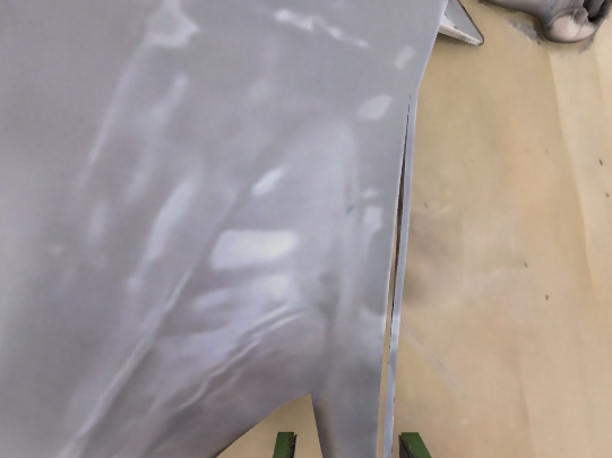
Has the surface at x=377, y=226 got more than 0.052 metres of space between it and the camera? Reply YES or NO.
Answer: YES.
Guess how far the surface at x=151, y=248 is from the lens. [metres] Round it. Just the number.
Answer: 0.09
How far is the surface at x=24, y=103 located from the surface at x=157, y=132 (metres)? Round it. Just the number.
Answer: 0.03
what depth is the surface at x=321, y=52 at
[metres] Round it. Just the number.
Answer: 0.09
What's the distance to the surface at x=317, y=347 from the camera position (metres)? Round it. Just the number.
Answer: 0.09
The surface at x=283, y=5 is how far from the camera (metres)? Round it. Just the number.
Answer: 0.09
